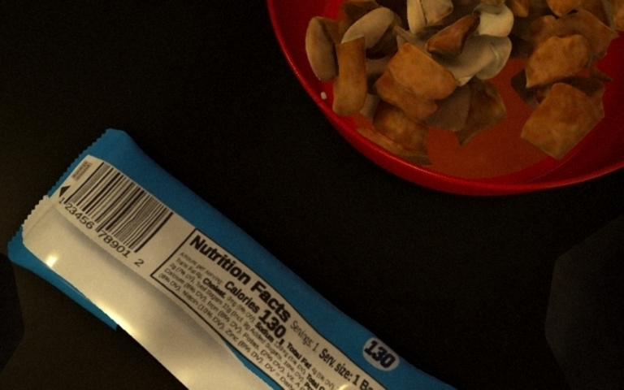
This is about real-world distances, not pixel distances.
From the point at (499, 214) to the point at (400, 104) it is 5 cm.
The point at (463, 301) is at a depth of 21 cm.
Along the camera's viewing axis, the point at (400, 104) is 21 cm out.
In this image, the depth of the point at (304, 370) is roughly 19 cm.
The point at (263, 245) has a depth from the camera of 21 cm.
